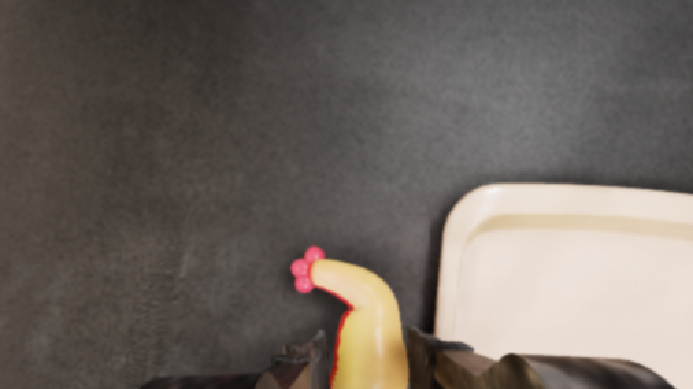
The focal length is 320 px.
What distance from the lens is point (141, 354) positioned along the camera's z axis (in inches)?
5.16

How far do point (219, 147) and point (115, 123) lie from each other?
4.7 cm

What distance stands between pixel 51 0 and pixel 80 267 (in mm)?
119

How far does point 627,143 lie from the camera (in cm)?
13.9

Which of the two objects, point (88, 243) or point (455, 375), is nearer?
point (455, 375)

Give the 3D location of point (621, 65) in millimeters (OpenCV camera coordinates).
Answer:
(123, -58, 142)

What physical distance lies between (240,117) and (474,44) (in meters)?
0.109

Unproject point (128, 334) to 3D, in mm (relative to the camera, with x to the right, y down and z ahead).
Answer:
(-91, 58, 131)

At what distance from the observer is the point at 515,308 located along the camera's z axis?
0.131m

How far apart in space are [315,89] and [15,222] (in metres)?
0.140

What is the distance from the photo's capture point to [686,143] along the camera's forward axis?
0.457 feet

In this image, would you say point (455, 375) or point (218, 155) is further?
point (218, 155)

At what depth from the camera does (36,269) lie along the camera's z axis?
13.3 centimetres

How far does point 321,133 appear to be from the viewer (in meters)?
0.138

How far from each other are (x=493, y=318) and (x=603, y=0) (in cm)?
15.1

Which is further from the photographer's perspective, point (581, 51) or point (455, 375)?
point (581, 51)

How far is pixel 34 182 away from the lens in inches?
5.33

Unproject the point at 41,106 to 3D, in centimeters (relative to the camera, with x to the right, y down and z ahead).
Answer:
(-13.3, -3.9, 13.8)

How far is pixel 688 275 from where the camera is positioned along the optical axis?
133 mm

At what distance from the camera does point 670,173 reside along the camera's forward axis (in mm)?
138

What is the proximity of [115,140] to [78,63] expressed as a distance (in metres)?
0.039
